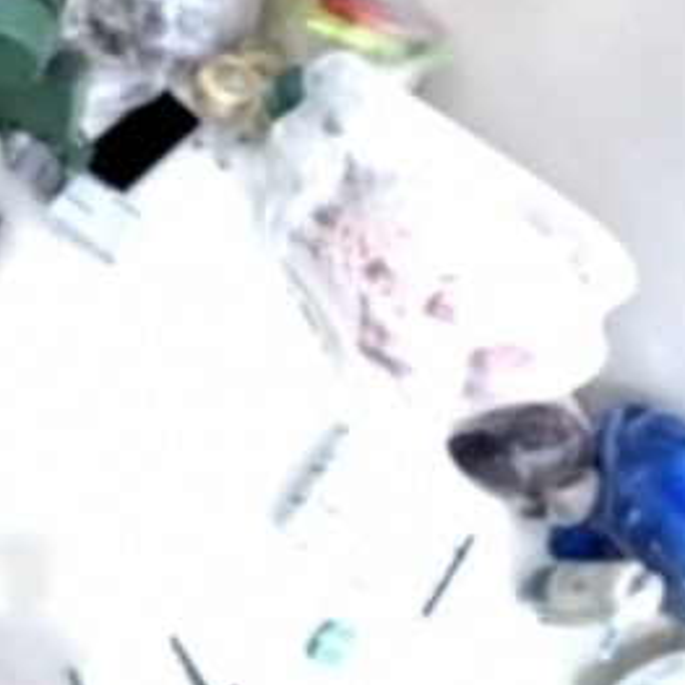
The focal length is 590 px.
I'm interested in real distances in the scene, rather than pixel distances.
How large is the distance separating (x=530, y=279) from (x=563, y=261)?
0.153ft

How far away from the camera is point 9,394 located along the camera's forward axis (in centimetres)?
54.4

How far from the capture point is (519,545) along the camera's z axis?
2.639 ft

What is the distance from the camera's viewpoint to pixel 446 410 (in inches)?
28.70

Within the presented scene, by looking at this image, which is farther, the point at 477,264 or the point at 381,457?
the point at 381,457

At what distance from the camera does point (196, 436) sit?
631mm

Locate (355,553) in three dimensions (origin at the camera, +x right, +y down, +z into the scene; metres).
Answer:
(0.026, 0.236, 0.642)

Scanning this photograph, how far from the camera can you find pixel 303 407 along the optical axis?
0.695m

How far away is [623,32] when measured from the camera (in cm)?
55.1

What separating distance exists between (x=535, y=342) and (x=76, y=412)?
1.652 feet

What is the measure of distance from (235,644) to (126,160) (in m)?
0.585

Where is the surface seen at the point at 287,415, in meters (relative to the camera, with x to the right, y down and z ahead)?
(-0.060, 0.085, 0.685)

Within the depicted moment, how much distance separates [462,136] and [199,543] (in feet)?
1.652

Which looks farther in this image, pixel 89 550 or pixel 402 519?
pixel 402 519

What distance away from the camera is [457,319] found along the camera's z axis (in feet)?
2.104

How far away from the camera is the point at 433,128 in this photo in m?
0.574

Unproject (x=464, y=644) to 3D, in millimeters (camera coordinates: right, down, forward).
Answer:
(188, 414, 739)

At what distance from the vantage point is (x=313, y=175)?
0.640m

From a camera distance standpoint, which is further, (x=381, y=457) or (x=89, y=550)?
(x=381, y=457)

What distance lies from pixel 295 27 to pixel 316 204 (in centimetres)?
26.7

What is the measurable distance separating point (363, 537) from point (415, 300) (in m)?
0.266
